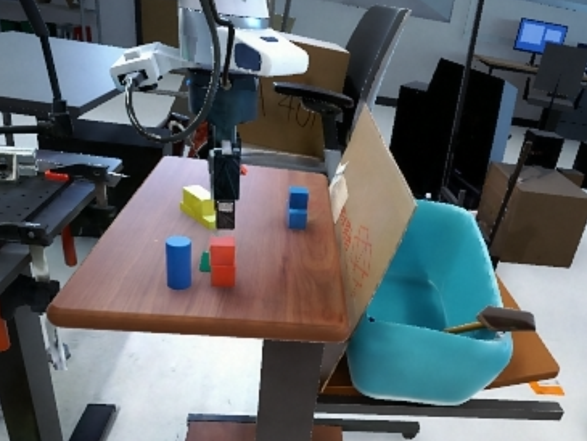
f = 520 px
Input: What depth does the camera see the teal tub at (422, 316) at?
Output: 90.6 cm
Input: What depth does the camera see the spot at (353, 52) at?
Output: 215.1 cm
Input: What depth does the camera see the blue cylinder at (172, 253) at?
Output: 65.2 cm
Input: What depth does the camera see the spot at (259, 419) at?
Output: 72.8 cm
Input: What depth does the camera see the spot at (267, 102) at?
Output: 186.5 cm
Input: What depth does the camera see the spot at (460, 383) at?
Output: 65.8 cm
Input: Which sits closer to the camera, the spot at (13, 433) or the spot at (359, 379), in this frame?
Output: the spot at (359, 379)
